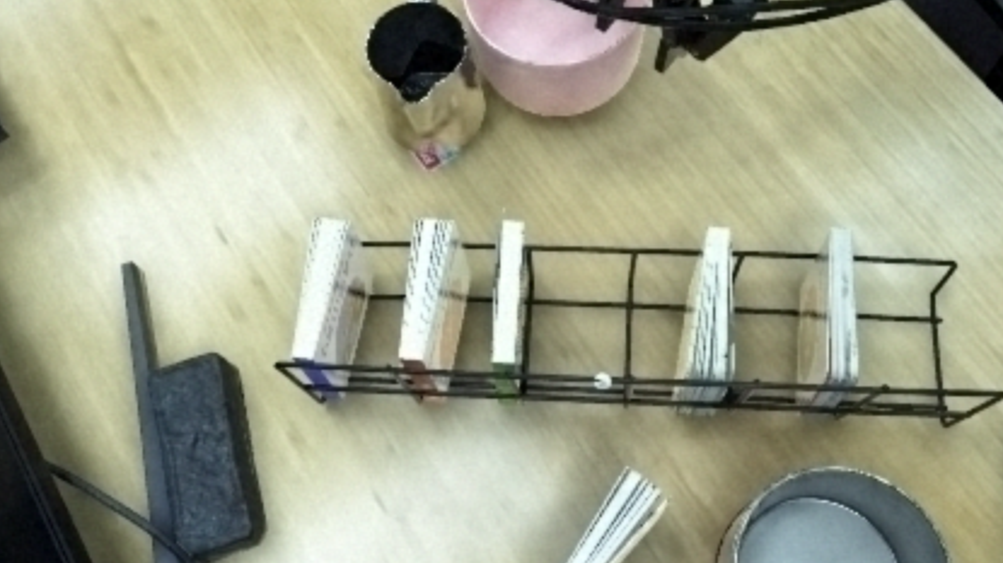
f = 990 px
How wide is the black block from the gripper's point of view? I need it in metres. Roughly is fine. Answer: 0.05 m.
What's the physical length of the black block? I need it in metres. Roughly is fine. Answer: 0.13 m.
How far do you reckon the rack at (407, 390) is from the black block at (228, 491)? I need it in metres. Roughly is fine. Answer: 0.13 m.
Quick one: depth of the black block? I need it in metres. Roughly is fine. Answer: 0.61 m.
